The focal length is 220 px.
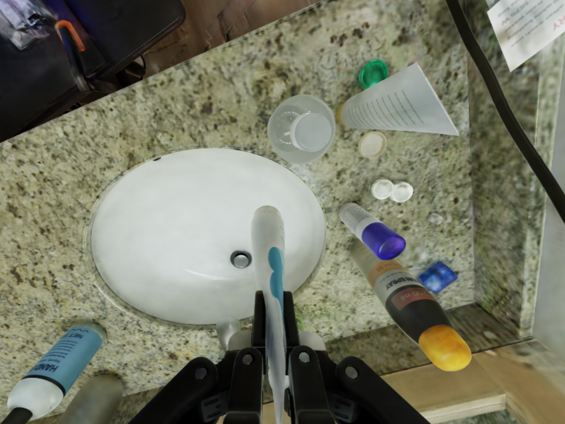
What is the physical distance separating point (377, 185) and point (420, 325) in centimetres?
18.9

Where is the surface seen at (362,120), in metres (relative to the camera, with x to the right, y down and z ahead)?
(0.083, -0.100, 0.236)

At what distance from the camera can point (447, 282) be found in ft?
1.33

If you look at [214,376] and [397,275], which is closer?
[214,376]

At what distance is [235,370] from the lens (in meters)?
0.09

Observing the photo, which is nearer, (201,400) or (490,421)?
(201,400)

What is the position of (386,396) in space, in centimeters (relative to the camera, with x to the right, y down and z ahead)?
(3.7, 6.6, 8.4)

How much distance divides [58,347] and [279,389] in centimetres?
48.5

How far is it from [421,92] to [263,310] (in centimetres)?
17.6

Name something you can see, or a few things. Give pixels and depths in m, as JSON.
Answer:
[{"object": "blue soap bottle", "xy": [48, 374], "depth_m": 0.310}, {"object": "white squeeze tube", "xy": [267, 270], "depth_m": 0.133}, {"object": "grey metal cup", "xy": [86, 404], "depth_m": 0.394}, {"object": "spray can", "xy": [412, 297], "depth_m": 0.249}]

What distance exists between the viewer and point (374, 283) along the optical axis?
0.977 feet

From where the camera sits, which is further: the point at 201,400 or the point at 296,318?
the point at 296,318

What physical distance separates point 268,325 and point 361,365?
0.145 ft

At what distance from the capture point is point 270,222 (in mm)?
207

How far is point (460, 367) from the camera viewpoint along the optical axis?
0.21 metres

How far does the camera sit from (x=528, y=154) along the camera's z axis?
7.70 inches

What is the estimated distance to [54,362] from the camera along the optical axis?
0.32m

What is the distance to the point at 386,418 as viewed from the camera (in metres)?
0.08
